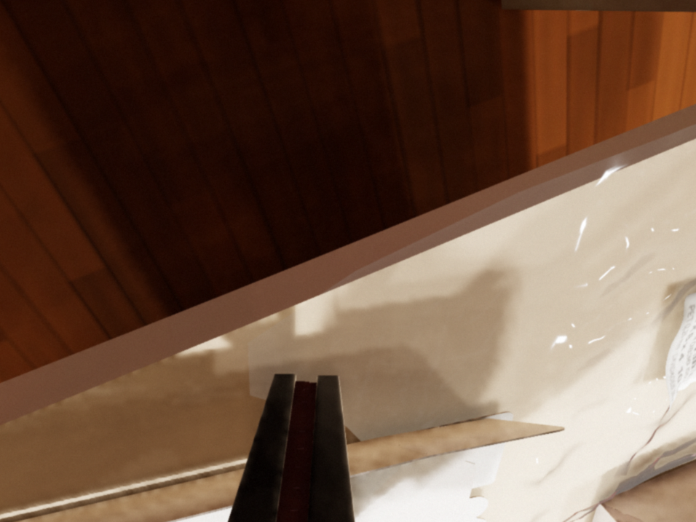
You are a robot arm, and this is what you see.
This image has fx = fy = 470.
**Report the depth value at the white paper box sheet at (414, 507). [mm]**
173 millimetres

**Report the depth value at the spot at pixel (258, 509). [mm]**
69 millimetres

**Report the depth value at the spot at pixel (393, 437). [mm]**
144 millimetres

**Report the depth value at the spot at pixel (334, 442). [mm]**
81 millimetres

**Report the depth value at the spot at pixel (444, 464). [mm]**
165 millimetres

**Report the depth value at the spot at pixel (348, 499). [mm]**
71 millimetres

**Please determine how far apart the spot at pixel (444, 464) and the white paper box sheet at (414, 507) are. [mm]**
23 millimetres

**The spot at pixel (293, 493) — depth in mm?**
73 millimetres

